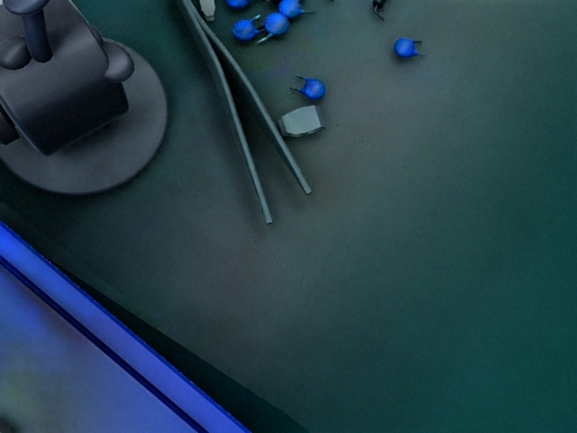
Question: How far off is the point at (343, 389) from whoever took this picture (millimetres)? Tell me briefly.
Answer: Estimated at 181 mm.

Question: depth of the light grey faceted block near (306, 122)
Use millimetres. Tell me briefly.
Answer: About 198 mm from the camera.

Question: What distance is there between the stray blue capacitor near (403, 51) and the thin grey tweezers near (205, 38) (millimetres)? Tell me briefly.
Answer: Best guess: 68 mm.

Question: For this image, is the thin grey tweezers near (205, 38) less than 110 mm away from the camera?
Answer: nope

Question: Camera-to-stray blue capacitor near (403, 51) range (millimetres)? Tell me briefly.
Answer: I'd say 209 mm.

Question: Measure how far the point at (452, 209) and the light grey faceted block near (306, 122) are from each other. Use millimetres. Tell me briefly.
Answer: They're about 56 mm apart.

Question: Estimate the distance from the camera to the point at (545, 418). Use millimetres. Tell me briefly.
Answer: That's 184 mm.

